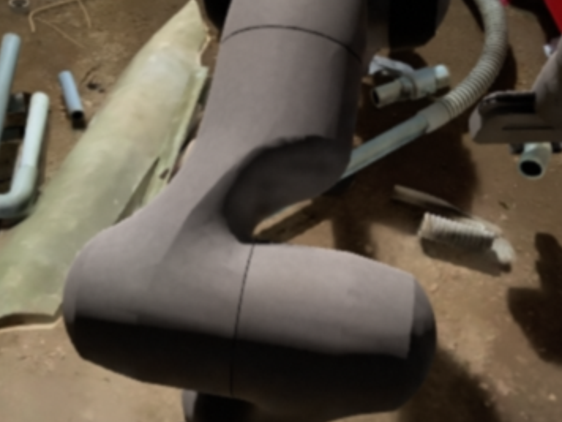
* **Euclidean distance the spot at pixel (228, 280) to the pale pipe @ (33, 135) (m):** 0.788
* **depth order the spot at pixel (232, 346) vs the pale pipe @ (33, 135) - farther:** pale pipe @ (33, 135)
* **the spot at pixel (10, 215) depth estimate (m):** 1.119
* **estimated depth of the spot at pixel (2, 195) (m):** 1.120
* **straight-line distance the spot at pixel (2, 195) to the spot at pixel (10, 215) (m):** 0.031
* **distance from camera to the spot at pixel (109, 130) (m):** 1.250
